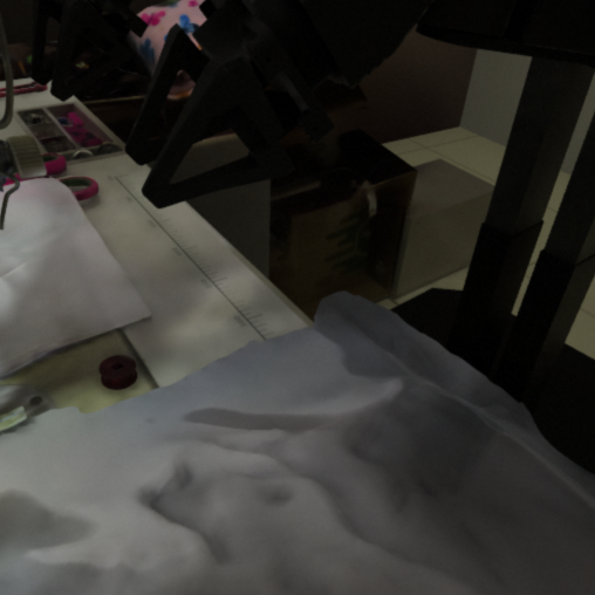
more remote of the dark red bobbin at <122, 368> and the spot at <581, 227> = spot at <581, 227>
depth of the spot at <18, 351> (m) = 0.34
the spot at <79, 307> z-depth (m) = 0.38
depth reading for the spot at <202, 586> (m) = 0.21
